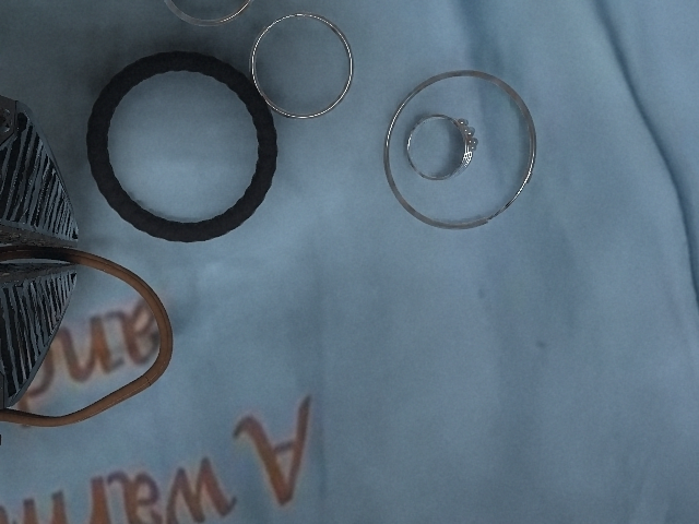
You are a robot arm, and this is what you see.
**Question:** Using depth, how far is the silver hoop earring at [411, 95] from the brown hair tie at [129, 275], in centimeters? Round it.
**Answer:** About 10 cm, straight-line.

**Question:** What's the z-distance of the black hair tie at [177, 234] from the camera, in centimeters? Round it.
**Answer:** Roughly 22 cm from the viewpoint.

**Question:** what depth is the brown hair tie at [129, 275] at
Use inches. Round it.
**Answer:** 8 in from the camera.

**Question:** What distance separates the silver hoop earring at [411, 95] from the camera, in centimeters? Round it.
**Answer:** The silver hoop earring at [411, 95] sits about 22 cm away.

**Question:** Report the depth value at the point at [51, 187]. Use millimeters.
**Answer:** Roughly 169 mm.

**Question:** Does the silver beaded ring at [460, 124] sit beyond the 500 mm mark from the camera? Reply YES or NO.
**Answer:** NO

